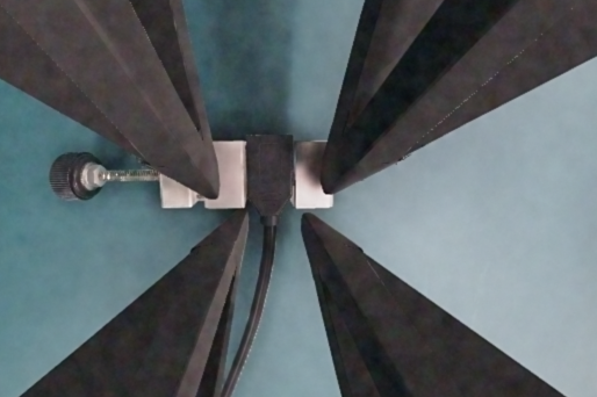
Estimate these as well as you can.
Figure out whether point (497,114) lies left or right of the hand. right
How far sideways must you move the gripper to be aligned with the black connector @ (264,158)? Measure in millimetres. left by 4 mm
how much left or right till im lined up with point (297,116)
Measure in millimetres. right by 11 mm
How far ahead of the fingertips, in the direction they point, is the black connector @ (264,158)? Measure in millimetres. around 8 mm
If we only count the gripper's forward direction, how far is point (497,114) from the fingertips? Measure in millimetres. around 36 mm
